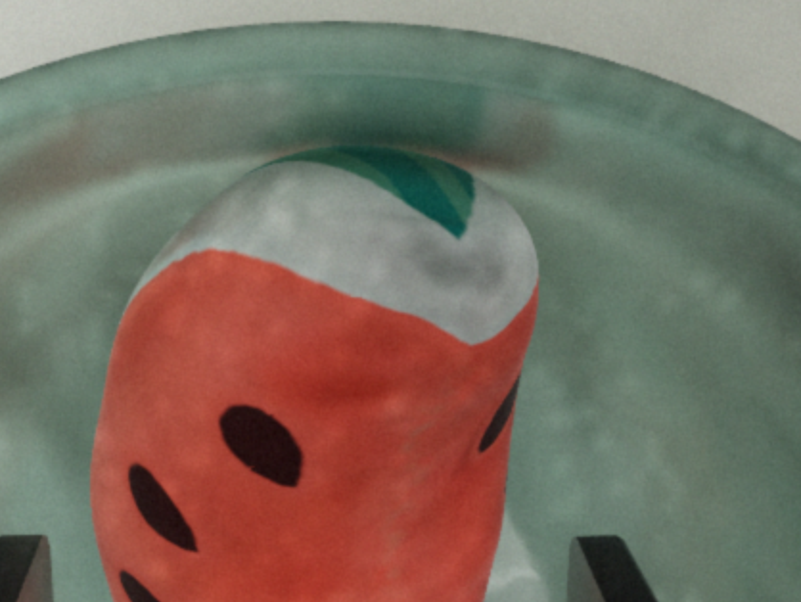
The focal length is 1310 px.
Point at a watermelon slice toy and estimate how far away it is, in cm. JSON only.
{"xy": [263, 601], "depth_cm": 14.7}
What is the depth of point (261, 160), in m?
0.144
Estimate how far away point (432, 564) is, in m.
0.150
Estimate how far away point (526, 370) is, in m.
0.190
